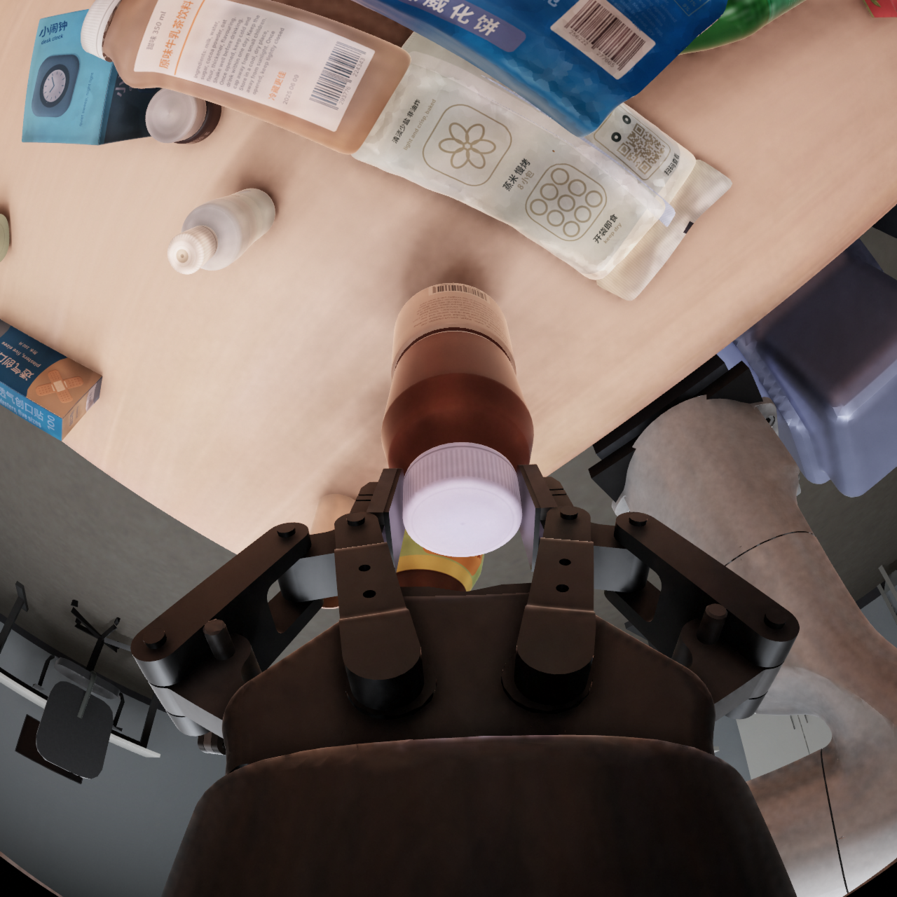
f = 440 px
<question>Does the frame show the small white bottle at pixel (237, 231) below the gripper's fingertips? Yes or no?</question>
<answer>No.</answer>
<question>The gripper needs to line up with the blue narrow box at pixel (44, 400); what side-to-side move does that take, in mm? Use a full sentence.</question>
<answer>Measured sideways from the fingers, the position of the blue narrow box at pixel (44, 400) is 342mm to the left.</answer>
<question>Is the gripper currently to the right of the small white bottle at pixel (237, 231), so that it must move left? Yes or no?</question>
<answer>yes</answer>
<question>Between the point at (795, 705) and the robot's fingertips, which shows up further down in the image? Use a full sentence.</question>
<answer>The point at (795, 705) is further down in the image.</answer>
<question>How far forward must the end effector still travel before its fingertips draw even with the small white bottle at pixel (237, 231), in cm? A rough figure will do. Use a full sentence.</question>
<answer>The approach depth from the fingertips to the small white bottle at pixel (237, 231) is about 8cm.</answer>
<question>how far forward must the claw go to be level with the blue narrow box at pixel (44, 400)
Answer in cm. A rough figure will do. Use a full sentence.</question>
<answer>Projected onto the approach axis, the distance from the fingertips to the blue narrow box at pixel (44, 400) comes to 11cm.</answer>
